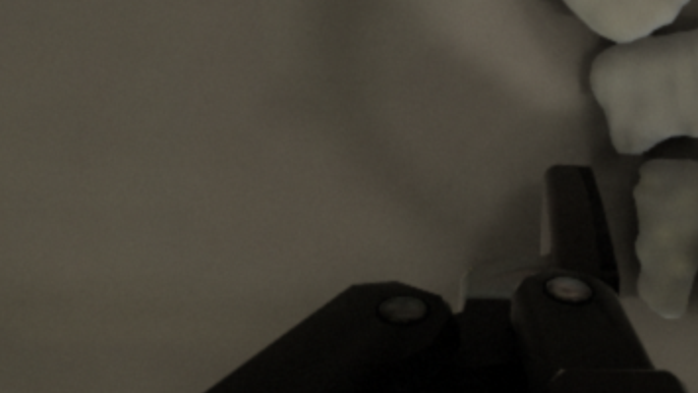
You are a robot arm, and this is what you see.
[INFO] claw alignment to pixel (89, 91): 8.9 centimeters left, 1.7 centimeters up
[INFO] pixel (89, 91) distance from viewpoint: 17.5 centimeters
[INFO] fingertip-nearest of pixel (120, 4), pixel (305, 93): pixel (305, 93)
